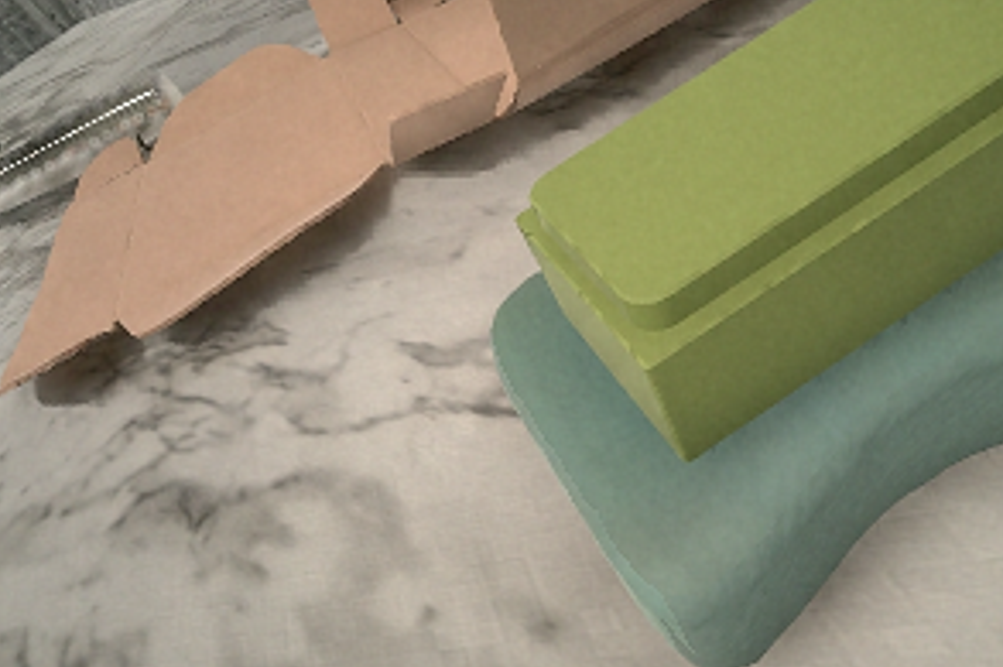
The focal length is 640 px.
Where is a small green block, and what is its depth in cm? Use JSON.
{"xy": [638, 244], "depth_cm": 6.2}
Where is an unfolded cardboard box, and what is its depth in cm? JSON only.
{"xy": [316, 138], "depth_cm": 24.1}
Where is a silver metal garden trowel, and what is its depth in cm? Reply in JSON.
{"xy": [42, 159], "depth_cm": 32.4}
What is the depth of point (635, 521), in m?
0.071
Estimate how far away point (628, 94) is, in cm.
19.3
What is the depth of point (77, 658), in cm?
12.7
